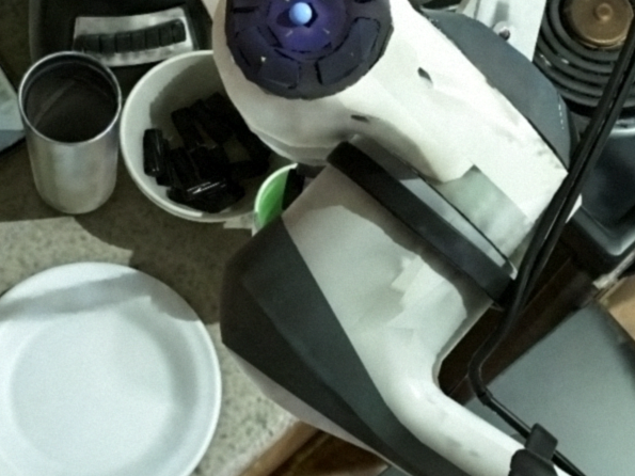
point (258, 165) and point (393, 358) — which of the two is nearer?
point (393, 358)

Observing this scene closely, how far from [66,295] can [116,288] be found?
0.044 metres

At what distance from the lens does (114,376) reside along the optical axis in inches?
52.30

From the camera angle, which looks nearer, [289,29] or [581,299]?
[289,29]

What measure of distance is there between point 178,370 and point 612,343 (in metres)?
0.415

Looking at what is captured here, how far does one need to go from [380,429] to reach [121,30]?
29.87 inches

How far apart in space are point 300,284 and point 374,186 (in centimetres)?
5.1

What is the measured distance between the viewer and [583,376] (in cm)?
144.7

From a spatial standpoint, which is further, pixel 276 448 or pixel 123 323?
pixel 276 448

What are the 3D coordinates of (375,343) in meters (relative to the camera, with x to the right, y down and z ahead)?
(0.024, 0.044, 0.648)

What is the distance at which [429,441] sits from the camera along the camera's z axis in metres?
0.648

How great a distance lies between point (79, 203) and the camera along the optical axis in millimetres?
1337

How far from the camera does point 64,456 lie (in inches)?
51.27

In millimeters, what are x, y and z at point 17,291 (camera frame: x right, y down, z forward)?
(-258, 46, 1323)

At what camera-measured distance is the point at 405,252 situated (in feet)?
2.116

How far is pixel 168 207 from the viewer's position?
1.298 metres

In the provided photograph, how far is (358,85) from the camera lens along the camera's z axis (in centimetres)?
62.0
